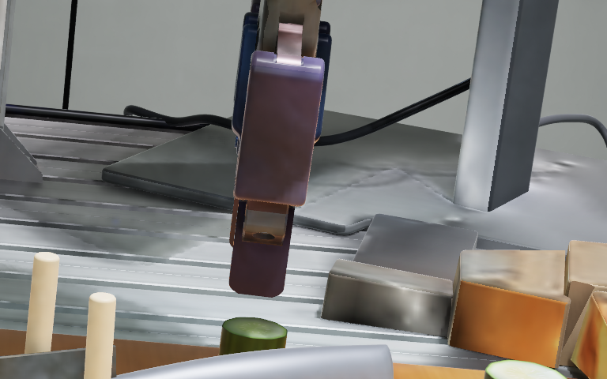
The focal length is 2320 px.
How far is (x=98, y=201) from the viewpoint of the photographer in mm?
1262

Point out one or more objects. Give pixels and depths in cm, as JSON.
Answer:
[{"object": "wooden dish rack", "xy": [39, 295], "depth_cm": 75.4}, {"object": "rectangular block", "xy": [510, 287], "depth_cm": 108.3}]

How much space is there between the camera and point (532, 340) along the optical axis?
108.6cm

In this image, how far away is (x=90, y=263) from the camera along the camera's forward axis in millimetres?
1153

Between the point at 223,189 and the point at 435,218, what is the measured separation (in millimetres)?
119

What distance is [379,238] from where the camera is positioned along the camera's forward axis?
1222mm

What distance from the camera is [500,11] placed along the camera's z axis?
1290 mm

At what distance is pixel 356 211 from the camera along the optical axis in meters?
1.282

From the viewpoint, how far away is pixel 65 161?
4.377 ft

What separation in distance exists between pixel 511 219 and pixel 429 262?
0.132m

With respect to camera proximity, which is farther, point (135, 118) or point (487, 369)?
point (135, 118)

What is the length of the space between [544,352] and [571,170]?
367mm

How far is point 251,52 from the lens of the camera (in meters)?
0.900

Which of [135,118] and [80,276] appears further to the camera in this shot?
[135,118]

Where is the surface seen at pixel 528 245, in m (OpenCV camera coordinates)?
(0.123, 0.030, 1.262)

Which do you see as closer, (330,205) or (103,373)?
(103,373)

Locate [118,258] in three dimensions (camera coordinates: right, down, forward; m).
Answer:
(-0.094, 0.035, 1.176)

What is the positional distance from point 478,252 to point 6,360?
1.391 ft
